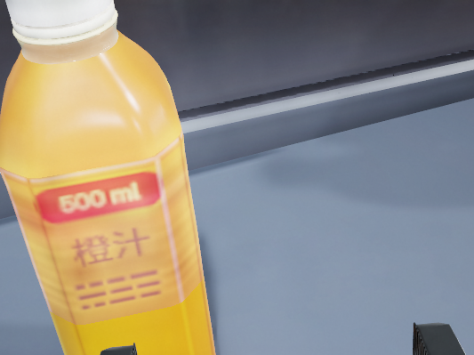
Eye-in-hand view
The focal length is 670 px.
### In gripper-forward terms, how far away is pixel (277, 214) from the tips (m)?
About 0.229 meters

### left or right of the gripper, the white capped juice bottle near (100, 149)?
Left

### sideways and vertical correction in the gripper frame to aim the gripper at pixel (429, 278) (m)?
0.101 meters right and 0.093 meters down

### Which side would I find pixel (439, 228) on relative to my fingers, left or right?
Right

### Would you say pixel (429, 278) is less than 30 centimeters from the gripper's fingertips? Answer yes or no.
Yes

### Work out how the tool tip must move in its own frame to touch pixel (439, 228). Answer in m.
0.118 meters right, 0.085 meters down and 0.203 meters forward

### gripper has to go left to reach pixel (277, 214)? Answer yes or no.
No

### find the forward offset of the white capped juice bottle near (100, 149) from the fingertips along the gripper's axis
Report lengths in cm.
About 5.6 centimeters

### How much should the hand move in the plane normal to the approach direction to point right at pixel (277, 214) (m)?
0.023 meters right and 0.089 meters down

